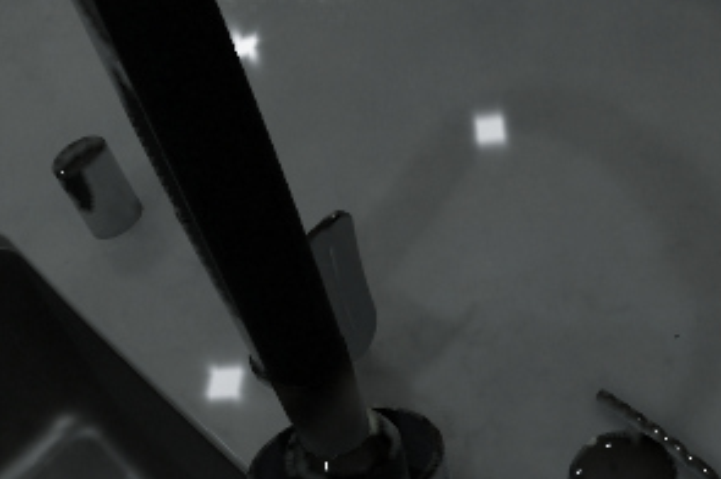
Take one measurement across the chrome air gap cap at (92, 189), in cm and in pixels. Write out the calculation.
Physical size ≈ 4.2 cm
Edges: (72, 202), (124, 171)
Apparent size = √((124 − 72)² + (202 − 171)²) = 61 px
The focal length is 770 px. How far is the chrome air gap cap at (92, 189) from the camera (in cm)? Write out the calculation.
Depth = focal length × physical size ÷ apparent size = 770 × 4.2 ÷ 61 = 53.0 cm
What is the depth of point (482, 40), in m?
0.568
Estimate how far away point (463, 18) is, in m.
0.597
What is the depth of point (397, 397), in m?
0.382
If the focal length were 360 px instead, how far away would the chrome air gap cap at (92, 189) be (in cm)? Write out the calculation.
Depth = focal length × physical size ÷ apparent size = 360 × 4.2 ÷ 61 = 24.8 cm
